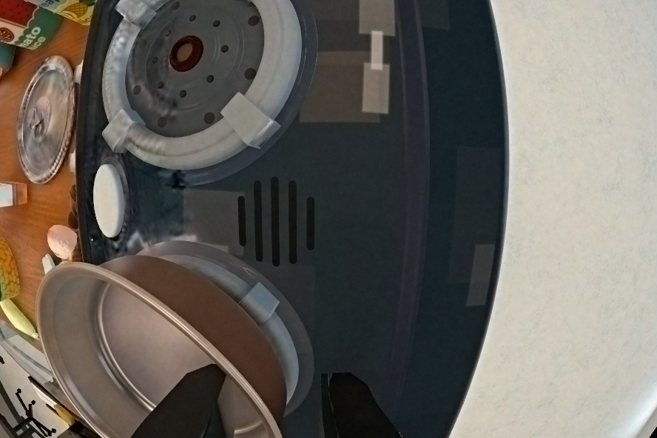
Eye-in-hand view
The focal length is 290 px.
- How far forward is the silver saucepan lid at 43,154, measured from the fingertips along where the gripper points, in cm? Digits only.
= 9.5
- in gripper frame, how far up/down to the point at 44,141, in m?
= 0.096 up
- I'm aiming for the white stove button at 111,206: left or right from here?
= left
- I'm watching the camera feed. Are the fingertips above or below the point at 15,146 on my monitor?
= below
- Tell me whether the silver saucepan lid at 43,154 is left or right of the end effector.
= left
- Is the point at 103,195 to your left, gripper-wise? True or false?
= true
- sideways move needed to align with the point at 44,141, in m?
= 0.186 left
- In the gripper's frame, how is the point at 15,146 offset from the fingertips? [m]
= 0.252 left / 0.099 up / 0.108 forward
